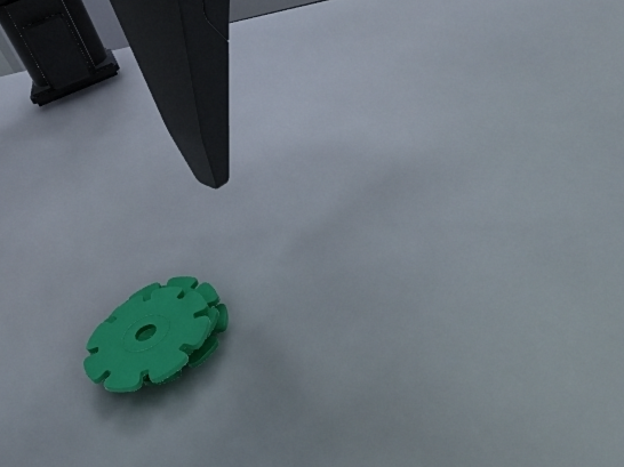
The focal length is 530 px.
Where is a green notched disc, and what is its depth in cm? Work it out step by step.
Position in the image: (134, 321)
Edges: (89, 378), (205, 300)
Apparent size = √((205 - 89)² + (378 - 300)²) = 140 px
Actual size ≈ 3.3 cm
Depth = focal length × actual size / apparent size = 530 × 3.3 / 140 = 12.5 cm
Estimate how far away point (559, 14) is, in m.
0.230
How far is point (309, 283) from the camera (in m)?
0.139
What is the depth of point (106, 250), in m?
0.185
